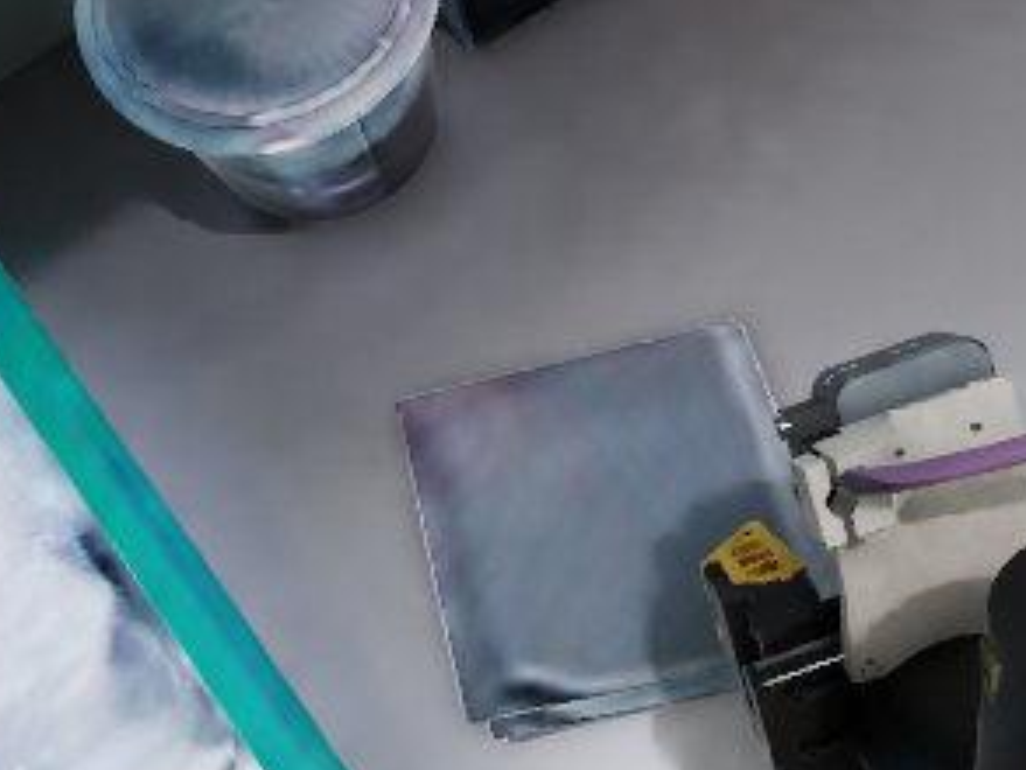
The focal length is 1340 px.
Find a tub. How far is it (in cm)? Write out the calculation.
Pixel: (204, 15)
Edges: (77, 18), (430, 28)
Apparent size = √((430 − 77)² + (28 − 18)²) = 353 px
Real size ≈ 13.6 cm
Distance from the camera = focal length × real size / apparent size = 1340 × 13.6 / 353 = 51.6 cm
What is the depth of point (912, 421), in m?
0.32
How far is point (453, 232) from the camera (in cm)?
57.5
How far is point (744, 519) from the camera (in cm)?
53.0
